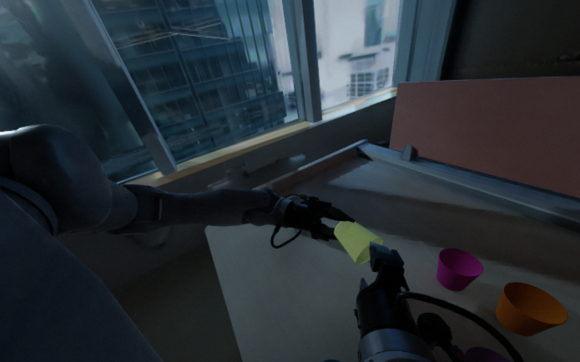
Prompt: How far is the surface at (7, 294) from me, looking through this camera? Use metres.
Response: 0.082 metres

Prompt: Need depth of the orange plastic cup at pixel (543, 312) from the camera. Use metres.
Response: 0.405 metres

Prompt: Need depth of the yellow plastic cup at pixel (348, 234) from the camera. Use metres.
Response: 0.422 metres

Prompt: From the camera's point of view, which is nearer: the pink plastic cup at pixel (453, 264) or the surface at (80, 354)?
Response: The surface at (80, 354)

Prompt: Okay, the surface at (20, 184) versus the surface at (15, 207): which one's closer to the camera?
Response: The surface at (15, 207)

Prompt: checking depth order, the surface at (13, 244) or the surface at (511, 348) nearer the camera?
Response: The surface at (13, 244)

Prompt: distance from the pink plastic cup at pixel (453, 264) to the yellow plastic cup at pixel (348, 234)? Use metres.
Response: 0.323 metres

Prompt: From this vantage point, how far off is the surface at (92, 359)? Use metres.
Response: 0.108 metres

